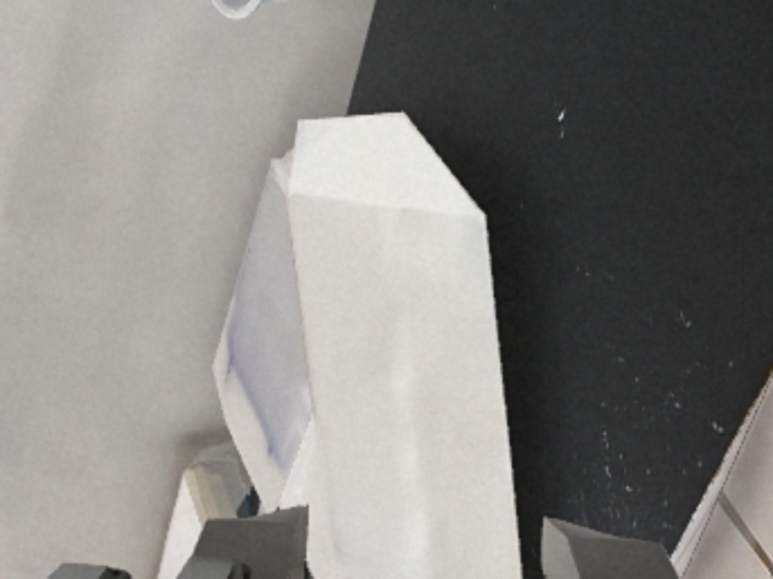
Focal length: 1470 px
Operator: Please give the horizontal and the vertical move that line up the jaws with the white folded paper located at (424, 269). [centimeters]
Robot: Right: 0.9 cm, up: 0.6 cm.
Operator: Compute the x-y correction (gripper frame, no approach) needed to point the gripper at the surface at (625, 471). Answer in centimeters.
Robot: Right: 7.0 cm, down: 4.9 cm.
